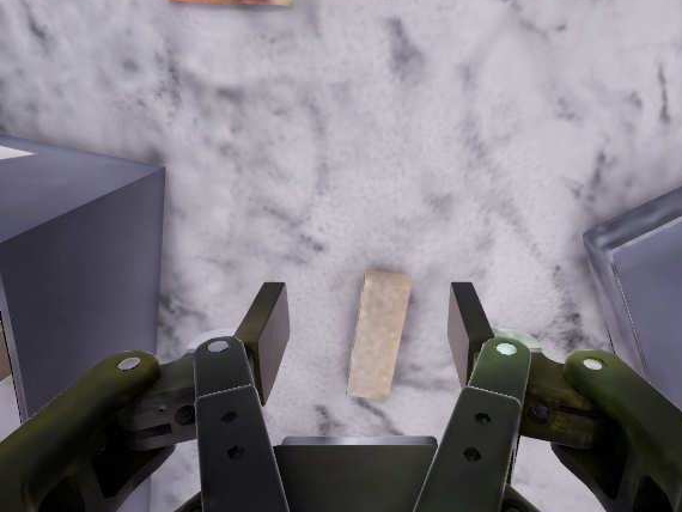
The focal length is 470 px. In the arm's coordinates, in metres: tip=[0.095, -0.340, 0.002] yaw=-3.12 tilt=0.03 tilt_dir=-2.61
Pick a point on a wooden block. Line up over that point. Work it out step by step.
Wooden block: pixel (383, 296)
Where the gripper would land: (369, 220)
Offset right in the picture ≈ 0.006 m
Offset up in the picture ≈ -0.038 m
Picture right, in the arm's axes = (cos(yaw), sin(yaw)) = (cos(-3.12), sin(-3.12)) = (-1.000, -0.022)
Picture up, in the arm's axes = (-sin(yaw), cos(yaw)) = (0.022, -1.000)
Move = offset right × picture right + offset up × picture up = 0.006 × (-1.000, -0.022) + (-0.038) × (0.022, -1.000) = (-0.007, 0.038) m
Target = tip + move = (0.095, -0.340) + (-0.007, 0.038) = (0.088, -0.302) m
Length of the move = √((-0.007)² + 0.038²) = 0.039 m
Lined up to begin with (within 0.02 m)? 0.039 ≥ 0.02, so no
